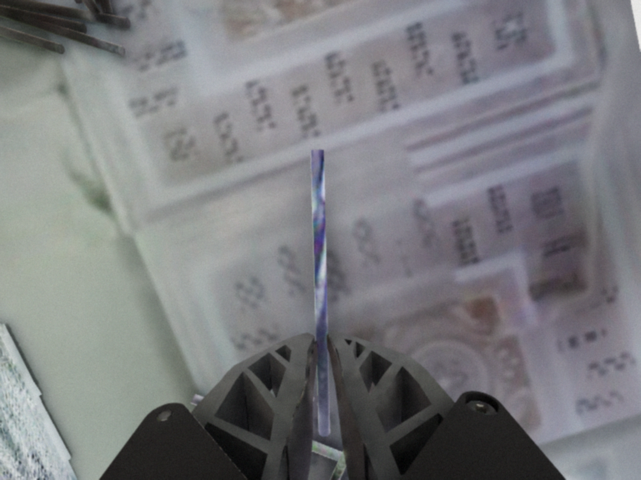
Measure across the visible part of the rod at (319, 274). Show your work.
Actual span ≈ 11.2 cm
Edges: (317, 149), (323, 436)
Apparent span = √((323 - 317)² + (436 - 149)²) = 287 px
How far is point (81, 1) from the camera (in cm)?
14.5
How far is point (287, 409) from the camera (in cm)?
6.7
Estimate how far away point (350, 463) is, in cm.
6.7
